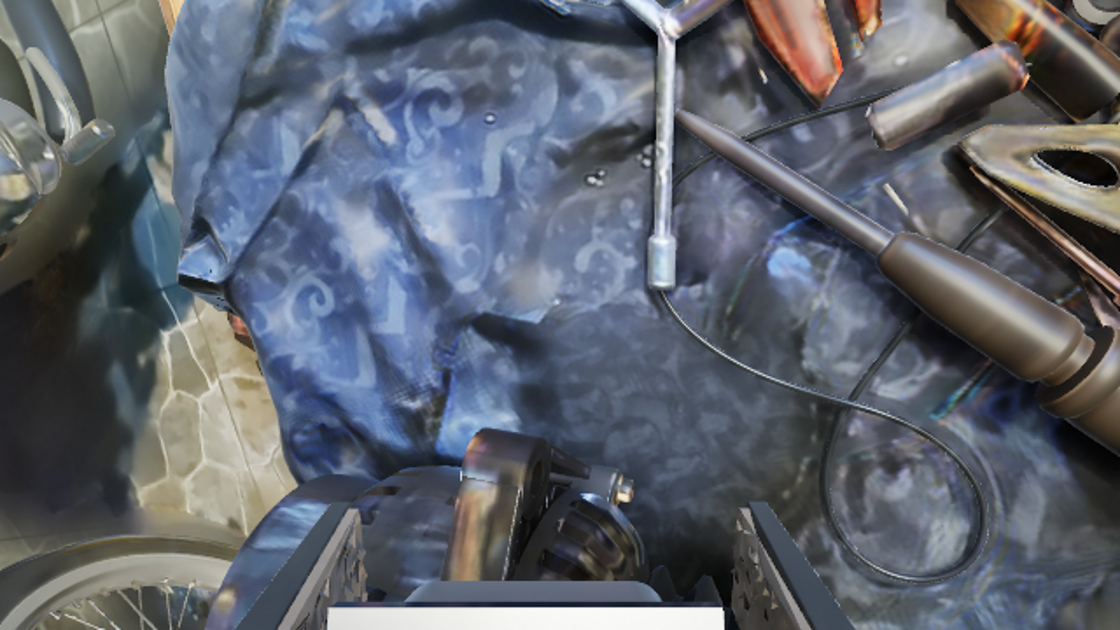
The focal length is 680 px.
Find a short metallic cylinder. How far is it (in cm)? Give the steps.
Position in the image: (926, 97)
Edge pixels: (936, 72), (958, 118)
Apparent size = sqrt((958 - 936)**2 + (118 - 72)**2) = 51 px
True size ~ 1.5 cm
Depth = focal length * true size / apparent size = 680 * 1.5 / 51 = 20.0 cm
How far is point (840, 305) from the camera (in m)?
0.246
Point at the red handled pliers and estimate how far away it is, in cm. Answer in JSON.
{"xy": [776, 23], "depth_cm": 22.4}
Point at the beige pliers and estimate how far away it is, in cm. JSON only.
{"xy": [991, 151], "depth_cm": 20.9}
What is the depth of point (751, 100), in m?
0.241
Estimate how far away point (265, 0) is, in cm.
27.6
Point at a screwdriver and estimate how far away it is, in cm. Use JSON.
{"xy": [958, 303], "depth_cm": 21.3}
